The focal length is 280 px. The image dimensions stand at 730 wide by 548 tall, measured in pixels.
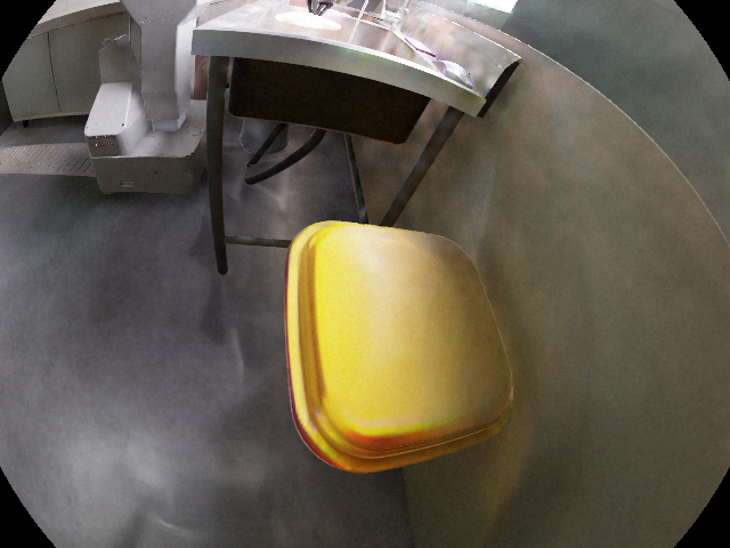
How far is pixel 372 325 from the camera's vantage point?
0.35 meters

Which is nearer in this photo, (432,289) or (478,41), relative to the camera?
(432,289)

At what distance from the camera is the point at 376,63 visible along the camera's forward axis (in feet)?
1.30

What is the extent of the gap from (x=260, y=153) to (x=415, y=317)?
1.23 m

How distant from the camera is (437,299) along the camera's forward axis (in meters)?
0.41

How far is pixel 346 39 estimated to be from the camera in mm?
754

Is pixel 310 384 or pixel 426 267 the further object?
pixel 426 267

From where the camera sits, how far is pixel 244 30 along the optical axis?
1.015 ft

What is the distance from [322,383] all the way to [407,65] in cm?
51.6

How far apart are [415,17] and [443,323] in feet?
3.48

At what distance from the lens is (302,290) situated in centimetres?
37.8

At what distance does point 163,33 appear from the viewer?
521 millimetres

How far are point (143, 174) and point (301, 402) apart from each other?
42.73 inches

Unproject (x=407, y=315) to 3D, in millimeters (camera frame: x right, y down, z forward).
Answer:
(57, 56, 375)

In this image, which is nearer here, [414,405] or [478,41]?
[414,405]

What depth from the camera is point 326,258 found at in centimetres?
39.4

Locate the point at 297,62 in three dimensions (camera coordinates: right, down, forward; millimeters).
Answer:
(-113, -352, 372)

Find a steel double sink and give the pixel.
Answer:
[333, 77]
